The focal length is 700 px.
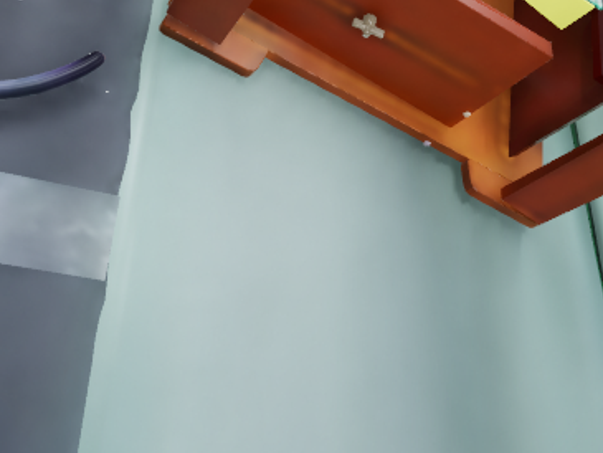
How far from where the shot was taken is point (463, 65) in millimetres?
498

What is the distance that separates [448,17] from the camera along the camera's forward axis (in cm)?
46.2

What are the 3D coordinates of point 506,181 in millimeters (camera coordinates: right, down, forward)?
(166, -39, 576)

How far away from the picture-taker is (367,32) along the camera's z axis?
1.528 ft

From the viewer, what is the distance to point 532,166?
60.0 centimetres

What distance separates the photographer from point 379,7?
466 millimetres

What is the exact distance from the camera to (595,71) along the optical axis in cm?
50.6

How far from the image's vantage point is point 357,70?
0.524 m

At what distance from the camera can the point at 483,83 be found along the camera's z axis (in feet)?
1.674

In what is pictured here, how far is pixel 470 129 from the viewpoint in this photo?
577 mm
